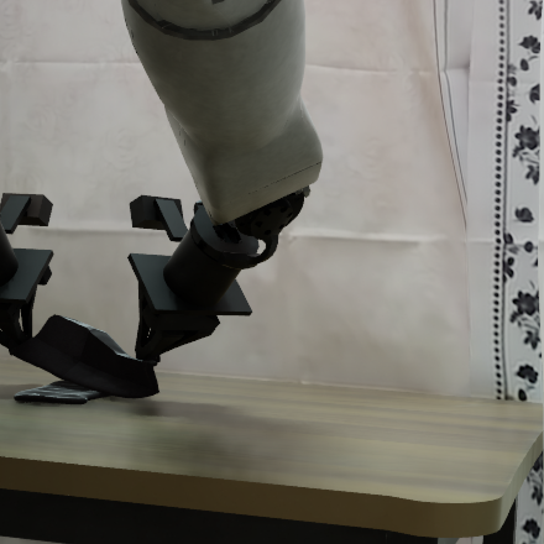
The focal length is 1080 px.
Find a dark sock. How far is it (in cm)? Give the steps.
Pixel: (97, 356)
Edges: (77, 384), (99, 330)
Size in pixels = √((99 − 77)² + (384 − 330)²) = 58 px
Physical size ≈ 5.8 cm
Distance from the camera = focal length × physical size / size in pixels = 1080 × 5.8 / 58 = 108.0 cm
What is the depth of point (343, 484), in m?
0.65
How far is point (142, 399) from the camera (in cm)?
101.0
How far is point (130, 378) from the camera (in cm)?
100.9
